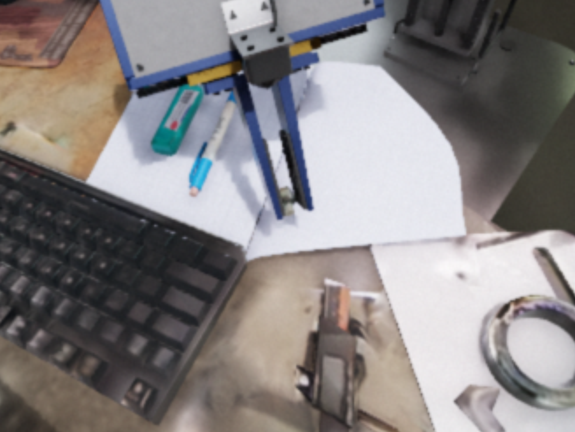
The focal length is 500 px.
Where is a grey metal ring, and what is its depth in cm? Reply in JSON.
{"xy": [560, 399], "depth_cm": 28.4}
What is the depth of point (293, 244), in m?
0.36
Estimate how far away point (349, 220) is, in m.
0.36
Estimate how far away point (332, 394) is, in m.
0.31
